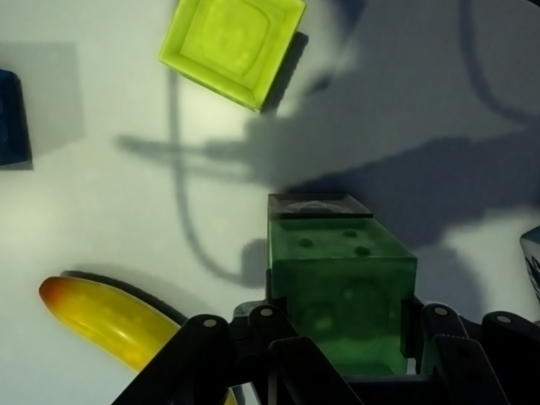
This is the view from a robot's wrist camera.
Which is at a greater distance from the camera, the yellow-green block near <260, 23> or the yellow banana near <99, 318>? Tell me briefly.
My answer is the yellow banana.
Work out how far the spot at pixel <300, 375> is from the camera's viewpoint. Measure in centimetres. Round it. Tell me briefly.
Somewhere near 8cm.
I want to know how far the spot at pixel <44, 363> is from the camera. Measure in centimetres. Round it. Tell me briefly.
I'd say 26cm.
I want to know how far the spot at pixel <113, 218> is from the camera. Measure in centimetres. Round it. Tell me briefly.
Somewhere near 24cm.
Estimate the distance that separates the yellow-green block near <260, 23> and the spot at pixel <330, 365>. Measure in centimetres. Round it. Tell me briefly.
Around 15cm, point to point.
